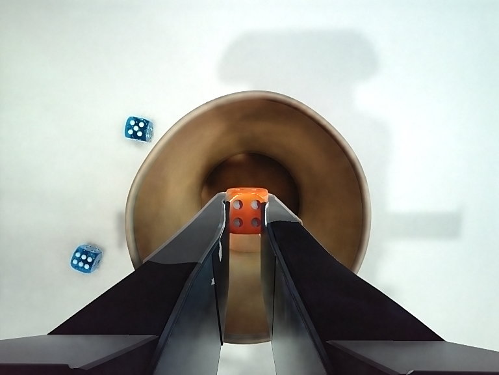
the blue die located at (89, 256) width = 1.5 centimetres
